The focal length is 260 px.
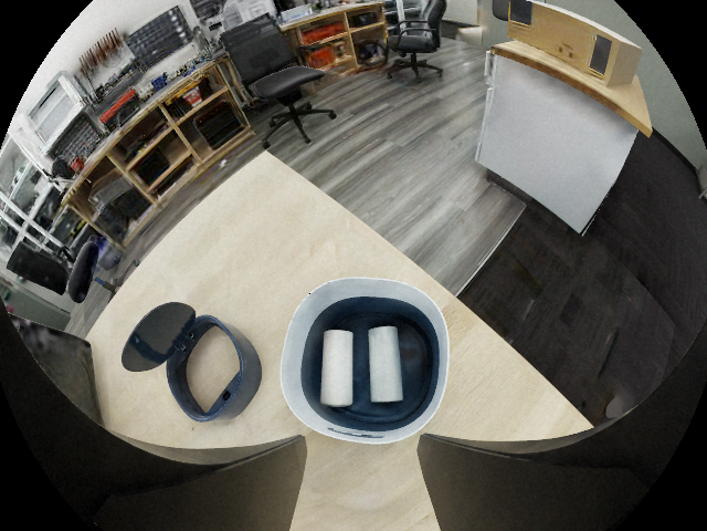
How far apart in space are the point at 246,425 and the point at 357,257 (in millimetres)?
269

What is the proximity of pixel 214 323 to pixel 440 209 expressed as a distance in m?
1.343

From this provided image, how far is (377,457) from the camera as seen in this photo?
22.6cm

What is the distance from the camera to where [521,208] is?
1.294 m

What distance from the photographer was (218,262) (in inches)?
15.34

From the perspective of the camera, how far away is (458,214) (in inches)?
53.28

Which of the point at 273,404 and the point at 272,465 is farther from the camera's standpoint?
the point at 273,404

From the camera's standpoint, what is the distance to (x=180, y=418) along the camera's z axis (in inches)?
10.81

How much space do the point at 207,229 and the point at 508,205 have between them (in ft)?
5.033

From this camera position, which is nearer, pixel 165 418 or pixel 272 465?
pixel 272 465

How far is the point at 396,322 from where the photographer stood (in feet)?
0.946

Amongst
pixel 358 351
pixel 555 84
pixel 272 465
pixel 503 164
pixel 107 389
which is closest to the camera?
pixel 272 465

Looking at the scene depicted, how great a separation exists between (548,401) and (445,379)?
7.36 inches

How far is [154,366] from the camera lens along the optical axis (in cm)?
24.8

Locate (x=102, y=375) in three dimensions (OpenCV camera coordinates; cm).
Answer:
(-55.2, 24.1, 32.9)

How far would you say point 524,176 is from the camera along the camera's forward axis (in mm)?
1174

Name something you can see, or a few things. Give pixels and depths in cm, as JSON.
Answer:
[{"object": "light grey inner ring", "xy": [354, 283], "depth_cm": 22.3}, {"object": "dark blue lid", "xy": [175, 323], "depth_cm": 25.4}]

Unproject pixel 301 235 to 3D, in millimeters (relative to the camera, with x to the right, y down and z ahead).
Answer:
(-79, -46, 381)
